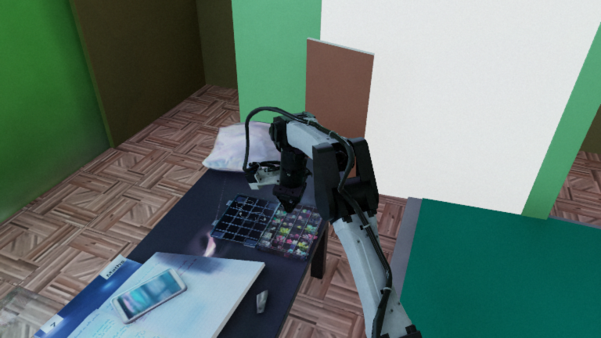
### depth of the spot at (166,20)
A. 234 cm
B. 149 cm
A. 234 cm

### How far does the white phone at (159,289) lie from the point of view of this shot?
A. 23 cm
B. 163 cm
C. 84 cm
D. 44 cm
C. 84 cm

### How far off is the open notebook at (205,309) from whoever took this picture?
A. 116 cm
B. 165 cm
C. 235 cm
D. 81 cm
D. 81 cm

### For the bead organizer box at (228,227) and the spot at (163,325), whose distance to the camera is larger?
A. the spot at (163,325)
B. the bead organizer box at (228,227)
B. the bead organizer box at (228,227)

